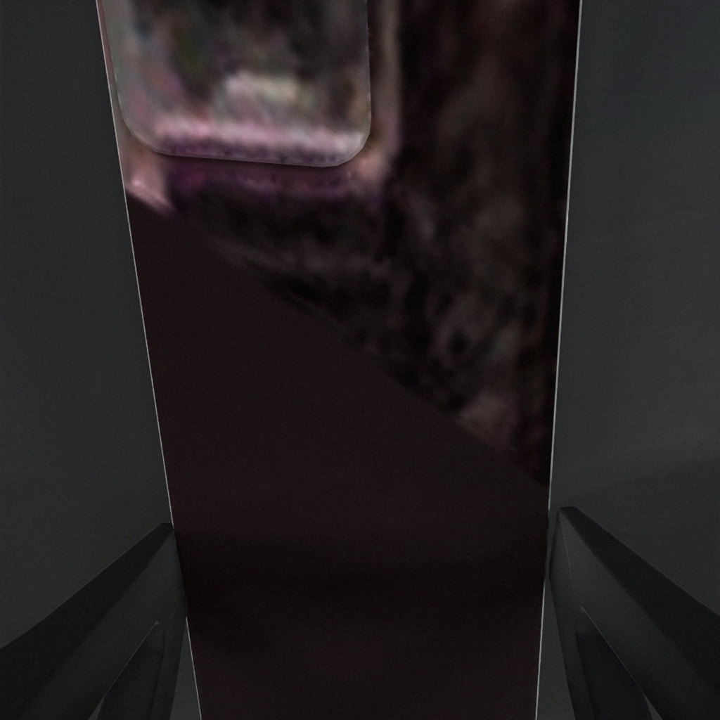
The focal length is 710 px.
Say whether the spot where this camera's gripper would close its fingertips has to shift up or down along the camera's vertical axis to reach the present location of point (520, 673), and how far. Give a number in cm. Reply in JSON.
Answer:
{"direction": "down", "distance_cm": 2.4}

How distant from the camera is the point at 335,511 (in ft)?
0.341

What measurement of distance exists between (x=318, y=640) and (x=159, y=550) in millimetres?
34

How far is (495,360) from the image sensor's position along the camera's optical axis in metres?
0.091

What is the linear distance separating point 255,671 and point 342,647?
1.6 cm

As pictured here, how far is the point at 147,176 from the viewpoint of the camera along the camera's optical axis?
0.079 metres

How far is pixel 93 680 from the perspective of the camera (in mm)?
78

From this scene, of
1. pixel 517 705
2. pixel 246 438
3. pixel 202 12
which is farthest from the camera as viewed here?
pixel 517 705

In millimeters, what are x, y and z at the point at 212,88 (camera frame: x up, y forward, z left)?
(28, 73, 15)

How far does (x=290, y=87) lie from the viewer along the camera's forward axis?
0.073m

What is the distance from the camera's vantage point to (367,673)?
0.122 m

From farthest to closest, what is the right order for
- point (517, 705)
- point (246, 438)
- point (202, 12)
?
1. point (517, 705)
2. point (246, 438)
3. point (202, 12)

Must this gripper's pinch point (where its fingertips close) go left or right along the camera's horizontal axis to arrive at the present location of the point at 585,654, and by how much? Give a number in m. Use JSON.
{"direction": "right", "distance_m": 0.029}

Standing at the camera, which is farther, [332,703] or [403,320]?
[332,703]

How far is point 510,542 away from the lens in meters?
0.107

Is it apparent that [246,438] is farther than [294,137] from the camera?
Yes

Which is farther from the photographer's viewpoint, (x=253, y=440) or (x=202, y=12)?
(x=253, y=440)

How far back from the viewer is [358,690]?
0.408 feet

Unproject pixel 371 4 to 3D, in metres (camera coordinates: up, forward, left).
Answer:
(0.035, 0.071, -0.001)

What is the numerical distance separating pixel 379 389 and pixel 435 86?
0.124 ft

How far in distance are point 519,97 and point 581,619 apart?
0.069 m

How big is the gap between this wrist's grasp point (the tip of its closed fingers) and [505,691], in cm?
3.9

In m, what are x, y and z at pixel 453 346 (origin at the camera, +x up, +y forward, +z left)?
(0.002, 0.090, -0.012)

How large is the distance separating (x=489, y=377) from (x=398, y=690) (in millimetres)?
65

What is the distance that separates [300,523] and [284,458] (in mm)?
12

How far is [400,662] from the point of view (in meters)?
0.121

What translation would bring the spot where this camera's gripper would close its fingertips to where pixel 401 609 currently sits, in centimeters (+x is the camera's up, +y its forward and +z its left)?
(-1.1, 0.2, -0.6)
